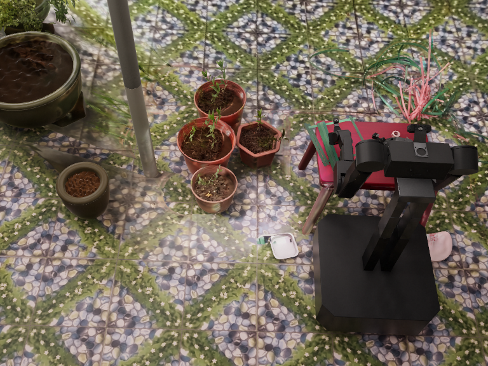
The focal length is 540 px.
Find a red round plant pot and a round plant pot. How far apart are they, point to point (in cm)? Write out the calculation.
Red round plant pot: pixel (195, 138), depth ≈ 337.6 cm
Round plant pot: pixel (220, 179), depth ≈ 330.4 cm
Gap across the image ≈ 30.1 cm
Depth gap = 337.6 - 330.4 = 7.2 cm
Total distance = √(gap across the image² + depth gap²) = √(30.1² + 7.2²) = 30.9 cm
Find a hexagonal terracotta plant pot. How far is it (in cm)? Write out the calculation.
Pixel: (260, 135)
Opposite edges: (240, 124), (274, 155)
Size in the image = √((274 - 240)² + (155 - 124)²) = 46 px
Physical size ≈ 29.9 cm
Depth = focal length · physical size / size in the image = 540 · 29.9 / 46 = 351.0 cm
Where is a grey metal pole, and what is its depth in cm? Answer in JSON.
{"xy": [147, 159], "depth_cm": 326.8}
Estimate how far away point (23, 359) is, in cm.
275.9
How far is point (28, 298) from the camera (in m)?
2.944
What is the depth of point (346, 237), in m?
2.956
